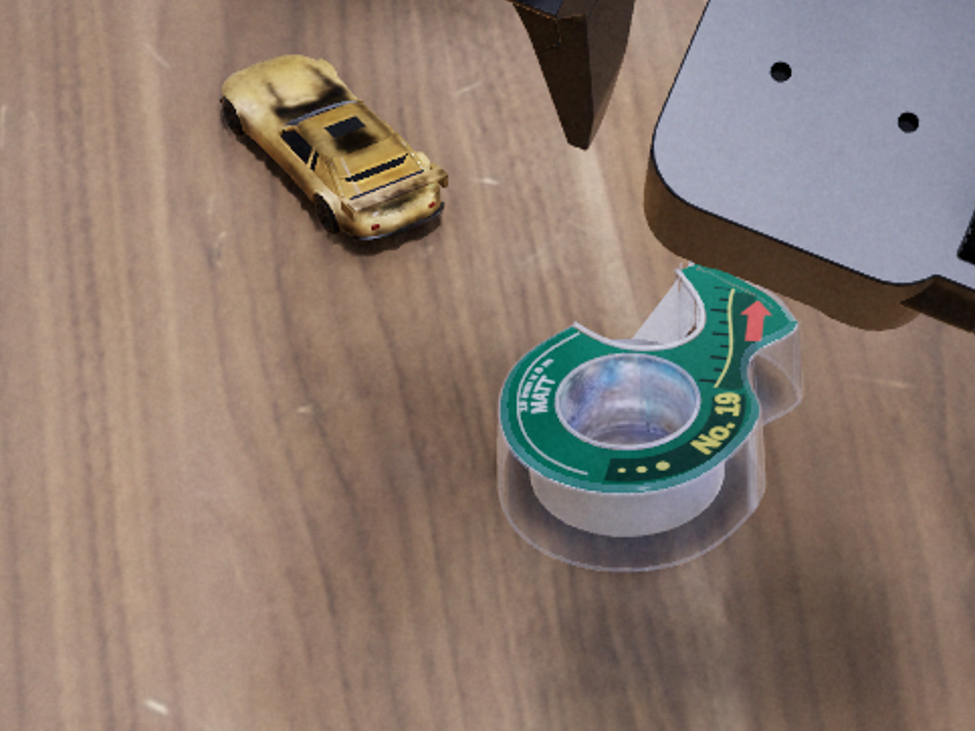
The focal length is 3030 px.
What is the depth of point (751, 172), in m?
0.440
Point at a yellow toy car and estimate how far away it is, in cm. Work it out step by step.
Location: (372, 180)
Edge pixels: (298, 184), (369, 108)
Size in pixels = √((369 - 298)² + (184 - 108)²) = 104 px
True size ≈ 2.6 cm
Distance from the camera = focal length × true size / size in pixels = 3030 × 2.6 / 104 = 75.8 cm
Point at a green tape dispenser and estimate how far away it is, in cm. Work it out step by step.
Location: (602, 475)
Edge pixels: (514, 364), (764, 466)
Size in pixels = √((764 - 514)² + (466 - 364)²) = 270 px
True size ≈ 5.8 cm
Distance from the camera = focal length × true size / size in pixels = 3030 × 5.8 / 270 = 65.1 cm
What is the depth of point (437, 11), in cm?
80.3
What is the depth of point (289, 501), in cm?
65.8
